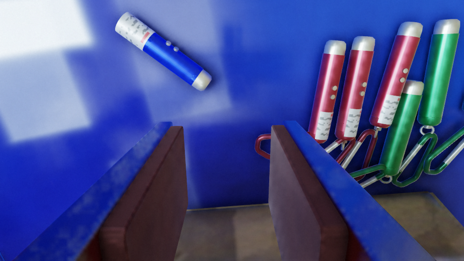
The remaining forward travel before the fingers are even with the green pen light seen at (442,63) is 0.10 m.
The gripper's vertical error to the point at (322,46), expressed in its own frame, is 0.03 m up.
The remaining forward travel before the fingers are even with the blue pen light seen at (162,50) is 0.10 m.
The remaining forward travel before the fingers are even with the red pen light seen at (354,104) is 0.10 m.
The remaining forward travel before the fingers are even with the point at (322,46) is 0.11 m.
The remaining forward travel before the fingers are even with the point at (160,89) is 0.11 m.
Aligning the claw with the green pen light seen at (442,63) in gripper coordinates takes 0.13 m right and 0.02 m up.
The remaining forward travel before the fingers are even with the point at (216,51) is 0.11 m.
